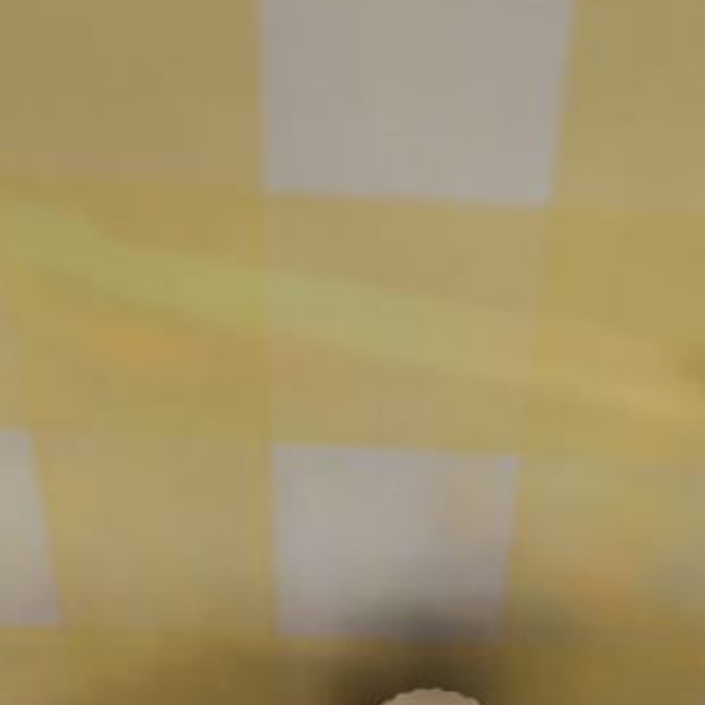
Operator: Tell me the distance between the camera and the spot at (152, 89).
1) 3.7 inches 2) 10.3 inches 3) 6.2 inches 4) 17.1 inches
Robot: 1) 3.7 inches
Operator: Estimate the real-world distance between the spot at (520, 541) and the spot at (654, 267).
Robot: 1.4 inches
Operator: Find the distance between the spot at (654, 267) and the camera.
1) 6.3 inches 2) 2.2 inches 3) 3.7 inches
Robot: 3) 3.7 inches
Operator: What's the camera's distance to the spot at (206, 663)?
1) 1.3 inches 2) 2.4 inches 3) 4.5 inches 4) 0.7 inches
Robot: 3) 4.5 inches
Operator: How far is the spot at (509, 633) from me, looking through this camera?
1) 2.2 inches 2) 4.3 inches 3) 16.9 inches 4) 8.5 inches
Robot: 2) 4.3 inches
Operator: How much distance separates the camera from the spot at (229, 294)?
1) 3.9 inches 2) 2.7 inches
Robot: 1) 3.9 inches
